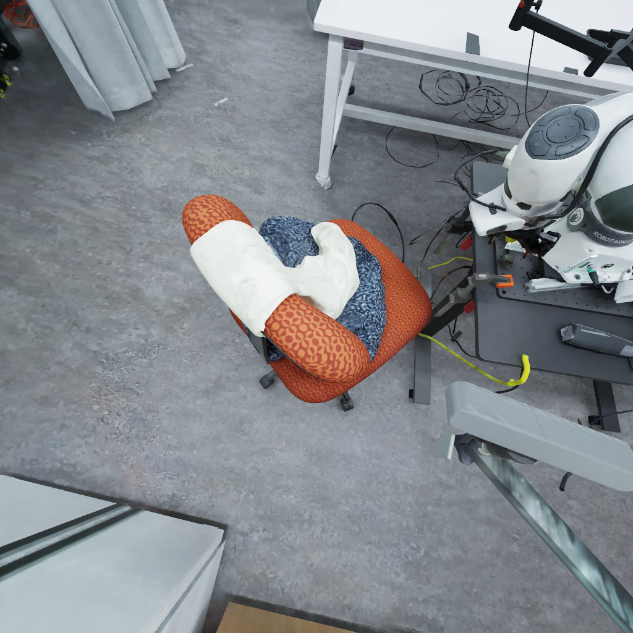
How far is the orange chair at (324, 377) located from the dark grey clamp at (454, 297) in inches? Number only.
Answer: 19.6
At what distance from the camera does the orange chair at (324, 377) appear in inches? Number only.
Answer: 21.0
Does the cream white cloth at (239, 250) appear deeper in the image than the dark grey clamp at (454, 297)? (yes/no)
Answer: no
What is the depth value of point (248, 588) in inches? Number only.
Answer: 45.5
Say the depth of point (486, 285). Use inches. Number only.
Answer: 31.5
I'm checking: point (176, 273) further than 40 inches from the camera? (yes/no)
Answer: yes
Is point (169, 573) in excess of 20 inches from the lens? (yes/no)
Answer: yes
How far apart, point to point, are point (169, 573) and the cream white cloth at (239, 250) in inches? Number only.
Answer: 29.4
